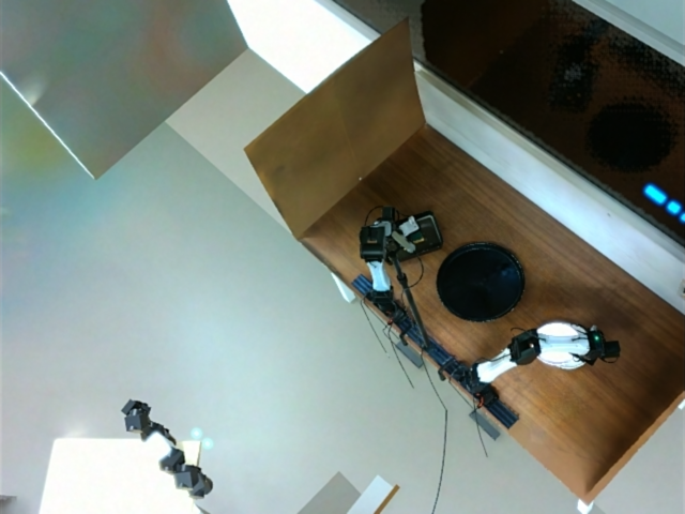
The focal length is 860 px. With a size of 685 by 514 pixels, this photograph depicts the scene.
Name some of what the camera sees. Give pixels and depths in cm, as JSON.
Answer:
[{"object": "black round tray", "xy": [500, 281], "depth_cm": 352.6}]

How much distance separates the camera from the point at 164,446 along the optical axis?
320.6 cm

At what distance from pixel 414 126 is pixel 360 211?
0.475 meters

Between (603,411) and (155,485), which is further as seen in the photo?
(155,485)

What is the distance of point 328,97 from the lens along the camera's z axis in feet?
10.904

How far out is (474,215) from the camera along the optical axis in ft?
12.104

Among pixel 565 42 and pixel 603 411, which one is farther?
pixel 603 411

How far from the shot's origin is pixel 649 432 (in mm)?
3141

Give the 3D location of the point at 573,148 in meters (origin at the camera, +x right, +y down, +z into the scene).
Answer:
(0.841, -0.396, 3.128)

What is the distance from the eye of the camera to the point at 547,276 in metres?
3.494

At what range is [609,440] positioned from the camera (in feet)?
10.357

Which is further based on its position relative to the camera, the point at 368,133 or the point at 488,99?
the point at 368,133

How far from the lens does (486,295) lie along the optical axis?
3.511 m

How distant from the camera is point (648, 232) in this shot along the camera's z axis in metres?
3.099

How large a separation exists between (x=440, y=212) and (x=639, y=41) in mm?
1464

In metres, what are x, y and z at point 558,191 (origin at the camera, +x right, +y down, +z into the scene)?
(0.853, -0.260, 3.392)

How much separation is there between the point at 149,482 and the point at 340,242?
128.1 centimetres

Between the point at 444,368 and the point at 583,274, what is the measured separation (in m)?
0.688
